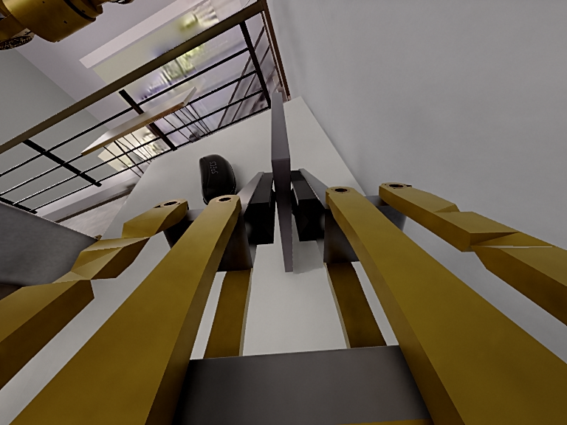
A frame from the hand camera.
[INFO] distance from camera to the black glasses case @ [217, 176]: 12.5 inches
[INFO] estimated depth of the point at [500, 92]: 2.6 inches
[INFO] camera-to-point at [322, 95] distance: 12.1 inches
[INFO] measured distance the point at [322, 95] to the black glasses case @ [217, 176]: 9.9 inches
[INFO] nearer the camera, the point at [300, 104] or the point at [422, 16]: The point at [422, 16]
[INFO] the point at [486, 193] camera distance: 3.2 inches
